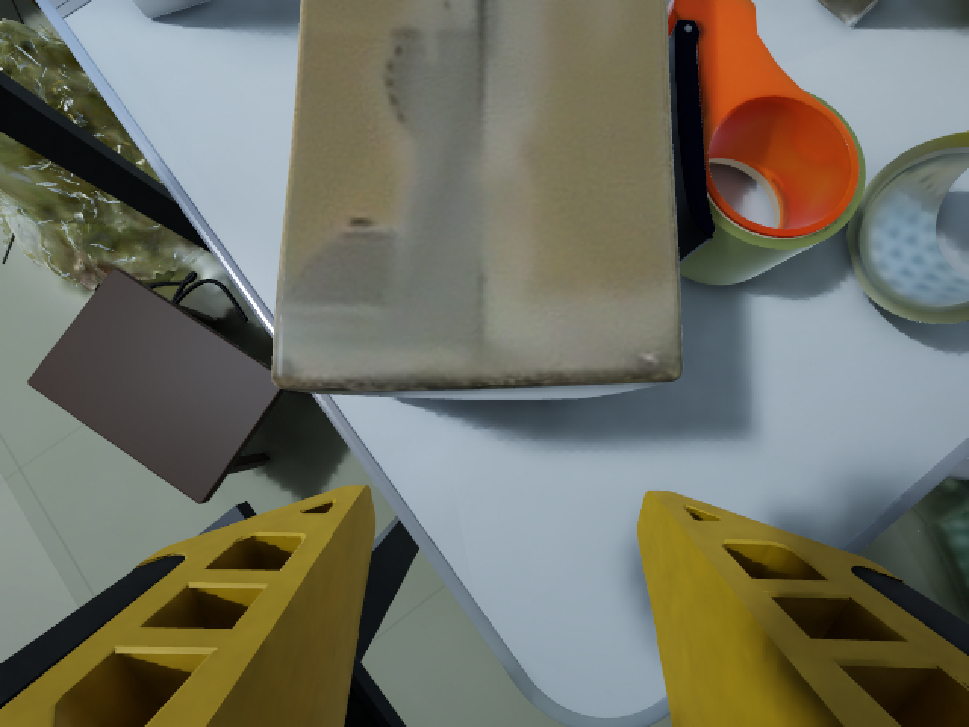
- Determine the axial distance between the fingertips and the spot at pixel <668, 379>. [cm]
- 4.6 cm.
- How far away along the pointing direction is the yellow tape roll seen at <934, 291> from the gripper fingertips (cm)?
- Around 16.9 cm to go.
- I want to know how far the spot at pixel <756, 400> is from the camera. [cm]
- Approximately 25.2 cm.
- How far ahead, along the approach direction, is the spot at pixel <903, 190> from the gripper fingers (cm)?
- Roughly 20.0 cm ahead of the tips.
- For the spot at pixel <668, 379>, give the up-or-down offset from the gripper's boresight in the wrist image. [cm]
- Around 0.4 cm up, I think.
- in my own camera frame should I move up or down so I'm pointing straight at the spot at pixel <903, 190>
- The gripper should go up.
- Where is the yellow tape roll seen at <934, 291> left-right relative to the gripper fingers, and how far (cm)?
- Looks like 25.1 cm to the right.
- Which direction and how far sideways to align the fingertips with the spot at pixel <756, 400> (cm)?
- I'd say 15.7 cm to the right.
